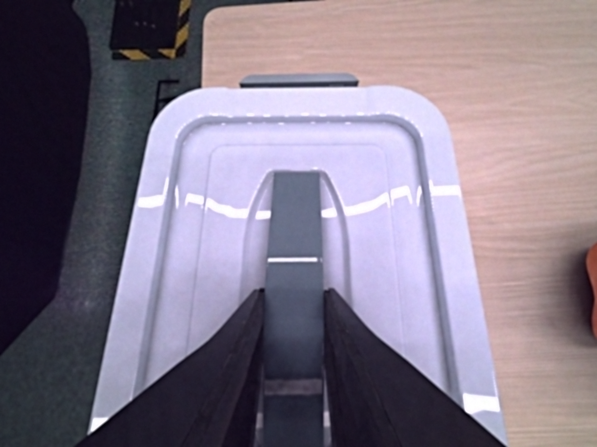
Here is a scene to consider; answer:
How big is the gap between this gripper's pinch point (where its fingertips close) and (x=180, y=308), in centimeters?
5.7

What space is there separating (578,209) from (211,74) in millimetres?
459

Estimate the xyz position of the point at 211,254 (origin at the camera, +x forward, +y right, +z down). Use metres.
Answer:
(0.111, -0.043, 0.016)

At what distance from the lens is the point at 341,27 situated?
0.295 metres

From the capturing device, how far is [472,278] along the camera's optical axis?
10.3cm

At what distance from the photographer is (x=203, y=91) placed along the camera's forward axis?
0.133 m

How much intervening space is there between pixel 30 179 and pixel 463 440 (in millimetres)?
1173

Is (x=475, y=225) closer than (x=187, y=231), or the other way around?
(x=187, y=231)

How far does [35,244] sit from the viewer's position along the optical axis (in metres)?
0.753

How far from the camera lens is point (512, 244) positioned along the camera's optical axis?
0.795ft

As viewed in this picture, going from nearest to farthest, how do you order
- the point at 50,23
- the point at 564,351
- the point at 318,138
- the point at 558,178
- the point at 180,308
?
1. the point at 180,308
2. the point at 318,138
3. the point at 564,351
4. the point at 558,178
5. the point at 50,23

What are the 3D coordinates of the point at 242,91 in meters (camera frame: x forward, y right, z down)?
(0.134, -0.034, -0.079)

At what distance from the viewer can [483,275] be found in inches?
9.36

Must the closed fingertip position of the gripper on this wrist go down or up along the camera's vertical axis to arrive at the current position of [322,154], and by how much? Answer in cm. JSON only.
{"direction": "up", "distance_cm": 7.1}

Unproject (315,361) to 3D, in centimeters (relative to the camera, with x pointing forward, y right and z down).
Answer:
(8.7, 0.7, 5.4)

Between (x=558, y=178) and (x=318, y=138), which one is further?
(x=558, y=178)

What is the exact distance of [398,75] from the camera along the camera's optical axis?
281 mm

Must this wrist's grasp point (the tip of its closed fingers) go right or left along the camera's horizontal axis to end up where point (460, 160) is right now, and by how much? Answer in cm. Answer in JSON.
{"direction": "right", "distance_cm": 19.0}

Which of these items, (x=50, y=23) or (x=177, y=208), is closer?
(x=177, y=208)

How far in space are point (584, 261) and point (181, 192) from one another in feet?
1.282

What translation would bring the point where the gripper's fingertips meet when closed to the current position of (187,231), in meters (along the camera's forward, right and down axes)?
(0.020, -0.056, -0.029)

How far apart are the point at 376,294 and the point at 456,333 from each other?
0.037 meters

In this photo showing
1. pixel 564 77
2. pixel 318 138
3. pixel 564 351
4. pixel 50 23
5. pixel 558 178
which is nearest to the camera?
pixel 318 138

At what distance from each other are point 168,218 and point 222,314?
58mm

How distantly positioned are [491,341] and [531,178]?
0.188 m

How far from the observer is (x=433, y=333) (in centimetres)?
10.3

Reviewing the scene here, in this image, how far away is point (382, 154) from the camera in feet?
0.406
